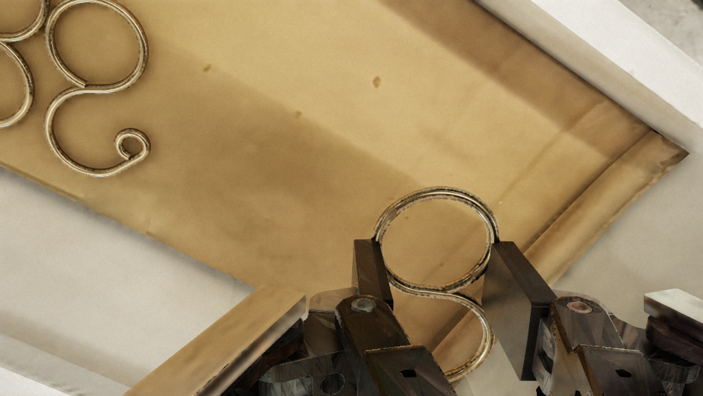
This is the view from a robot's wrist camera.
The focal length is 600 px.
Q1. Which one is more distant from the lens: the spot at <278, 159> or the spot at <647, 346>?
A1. The spot at <278, 159>.

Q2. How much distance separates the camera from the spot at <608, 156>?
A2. 23.8 centimeters.

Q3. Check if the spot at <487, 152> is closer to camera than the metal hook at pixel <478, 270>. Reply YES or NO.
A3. NO.

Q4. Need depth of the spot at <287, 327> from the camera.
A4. 11.4 centimeters.

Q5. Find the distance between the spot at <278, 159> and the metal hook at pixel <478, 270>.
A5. 10.2 centimeters.

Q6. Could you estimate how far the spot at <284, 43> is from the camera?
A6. 21.8 centimeters.

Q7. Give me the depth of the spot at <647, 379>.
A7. 9.6 centimeters.

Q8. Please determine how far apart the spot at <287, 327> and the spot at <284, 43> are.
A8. 13.2 centimeters.

